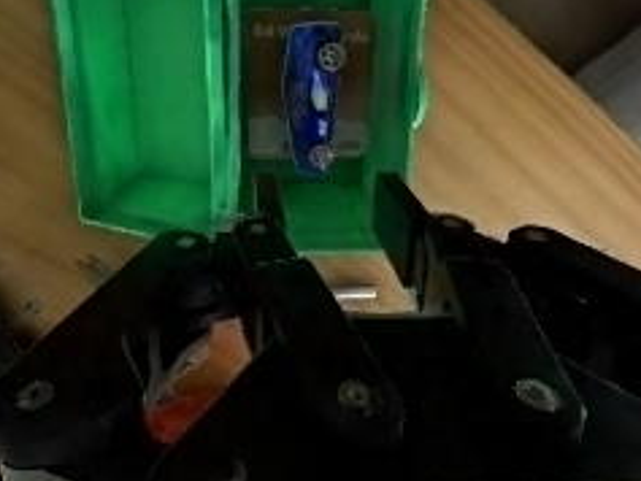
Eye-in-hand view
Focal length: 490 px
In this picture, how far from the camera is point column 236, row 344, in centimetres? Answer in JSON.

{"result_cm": 32.7}

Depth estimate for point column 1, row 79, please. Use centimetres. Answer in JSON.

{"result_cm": 21.7}

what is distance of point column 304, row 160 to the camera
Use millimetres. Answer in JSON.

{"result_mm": 205}

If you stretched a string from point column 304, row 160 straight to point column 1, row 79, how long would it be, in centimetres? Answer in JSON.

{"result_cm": 16.2}

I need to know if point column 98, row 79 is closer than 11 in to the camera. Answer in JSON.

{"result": true}

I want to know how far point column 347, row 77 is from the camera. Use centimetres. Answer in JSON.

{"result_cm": 21.9}

